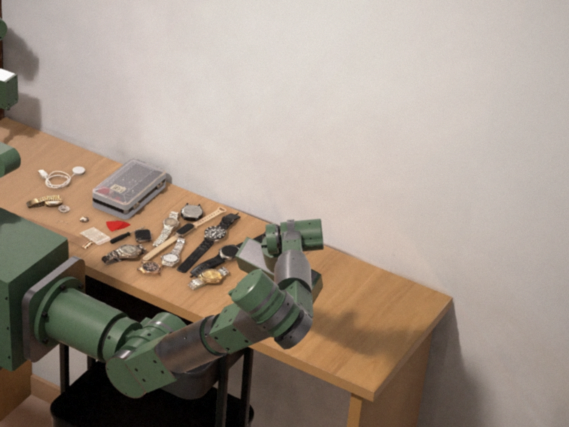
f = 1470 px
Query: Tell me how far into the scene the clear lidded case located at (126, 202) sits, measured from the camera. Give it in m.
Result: 3.13m
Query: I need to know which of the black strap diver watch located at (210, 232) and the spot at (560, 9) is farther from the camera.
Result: The black strap diver watch located at (210, 232)
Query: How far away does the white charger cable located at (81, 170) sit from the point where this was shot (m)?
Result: 3.29m
